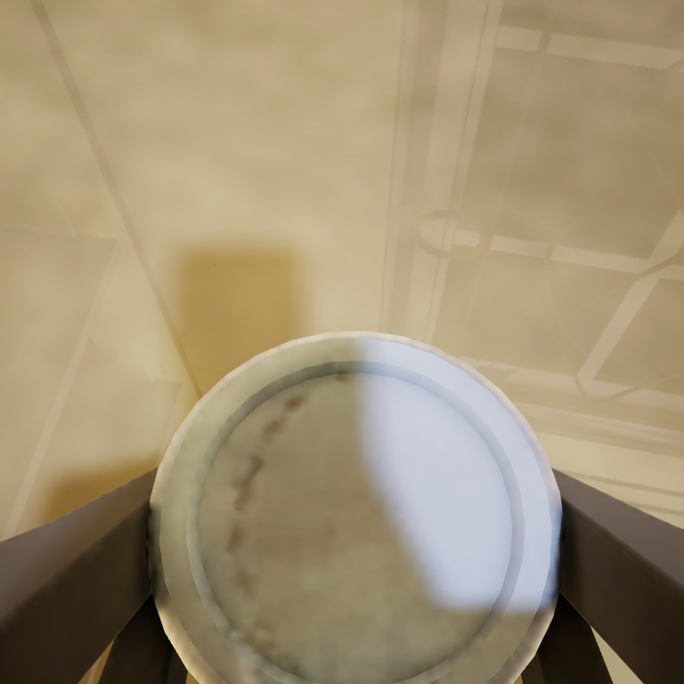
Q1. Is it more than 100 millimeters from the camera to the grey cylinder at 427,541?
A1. No

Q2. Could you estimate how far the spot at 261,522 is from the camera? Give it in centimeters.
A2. 7.7

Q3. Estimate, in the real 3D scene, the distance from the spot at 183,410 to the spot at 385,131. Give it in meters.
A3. 0.087

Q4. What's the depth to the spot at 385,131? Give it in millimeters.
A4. 203

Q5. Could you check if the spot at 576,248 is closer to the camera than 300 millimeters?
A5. Yes

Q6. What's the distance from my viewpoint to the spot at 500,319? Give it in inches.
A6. 7.0

